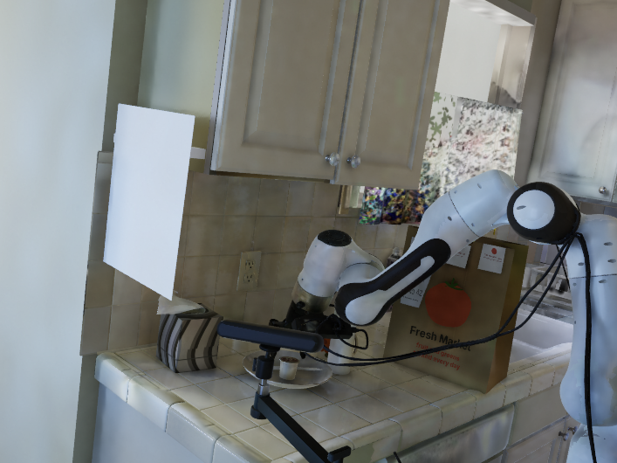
| direct distance the striped box @ x=184, y=331–the cabinet door @ x=392, y=36 | 2.8 feet |
| camera-to-spot at x=486, y=364 distance | 5.2 feet |
| the striped box @ x=184, y=331 distance from lens | 4.7 feet |
| distance from the spot at x=235, y=165 to the spot at x=486, y=364 | 2.7 feet |
| measured depth of the cabinet door @ x=392, y=36 | 5.0 feet |
| the spot at x=338, y=21 ↔ the white napkin @ x=173, y=307 distance | 2.4 feet |
| estimated 3D distance, the spot at x=423, y=105 to the spot at x=614, y=186 | 4.6 feet |
